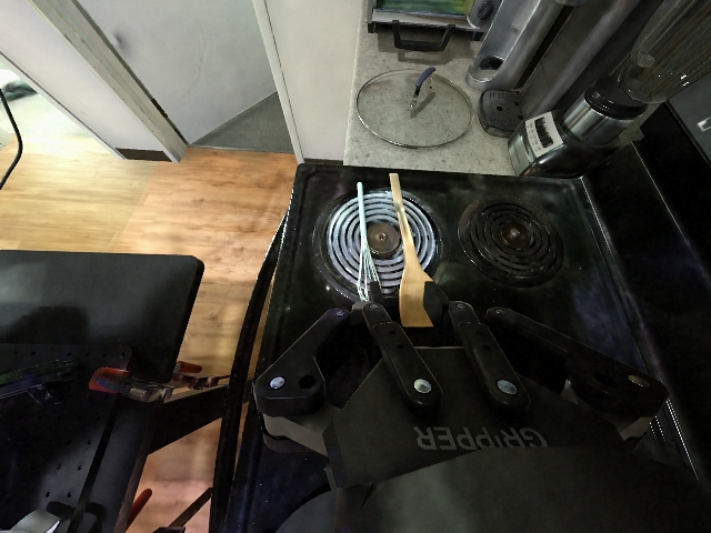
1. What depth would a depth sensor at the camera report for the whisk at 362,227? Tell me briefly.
Roughly 37.0 cm from the viewpoint.
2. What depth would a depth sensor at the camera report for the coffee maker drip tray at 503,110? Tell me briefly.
Roughly 56.7 cm from the viewpoint.
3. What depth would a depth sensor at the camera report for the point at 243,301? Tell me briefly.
Roughly 126.3 cm from the viewpoint.
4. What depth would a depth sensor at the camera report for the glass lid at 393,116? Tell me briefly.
Roughly 54.6 cm from the viewpoint.
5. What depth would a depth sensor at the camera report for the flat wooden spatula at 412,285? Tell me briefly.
Roughly 34.5 cm from the viewpoint.
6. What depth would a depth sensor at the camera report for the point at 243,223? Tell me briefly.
Roughly 145.0 cm from the viewpoint.
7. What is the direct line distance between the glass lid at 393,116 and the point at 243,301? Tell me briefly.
About 117.8 cm.
